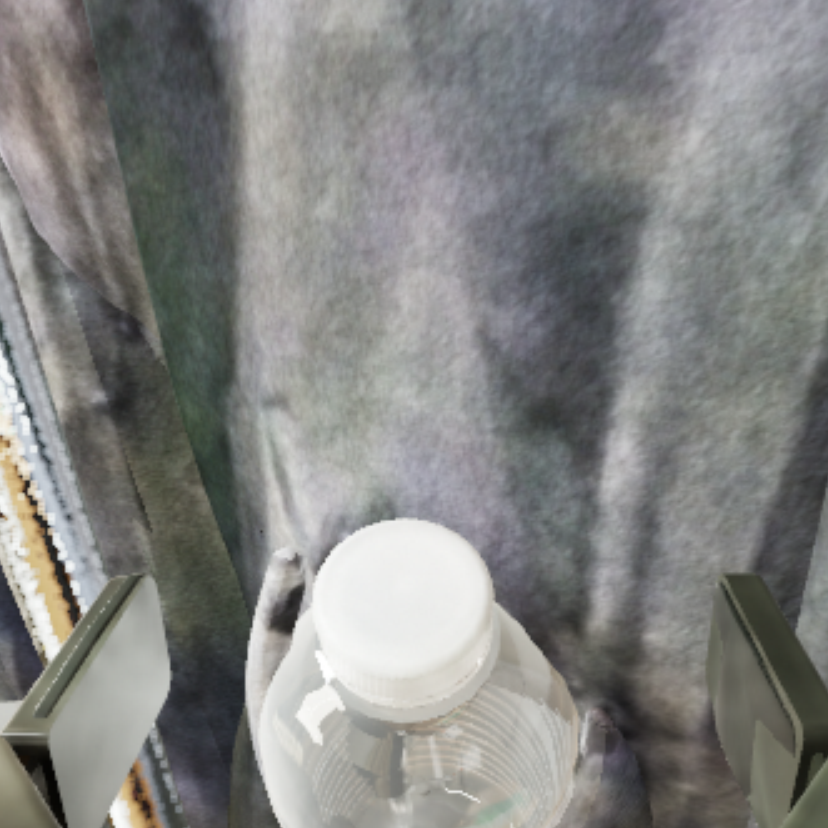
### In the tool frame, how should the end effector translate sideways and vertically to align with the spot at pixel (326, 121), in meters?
left: 0.017; up: 0.071

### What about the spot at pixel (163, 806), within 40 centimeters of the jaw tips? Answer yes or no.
Yes

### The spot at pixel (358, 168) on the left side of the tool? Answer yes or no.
Yes

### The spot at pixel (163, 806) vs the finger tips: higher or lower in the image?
Lower

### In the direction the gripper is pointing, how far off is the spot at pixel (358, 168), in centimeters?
1.7

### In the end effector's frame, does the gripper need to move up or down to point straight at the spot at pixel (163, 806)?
down

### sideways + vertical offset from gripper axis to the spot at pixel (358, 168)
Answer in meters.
left: 0.012; up: 0.064

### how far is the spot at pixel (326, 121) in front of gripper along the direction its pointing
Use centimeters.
2.0

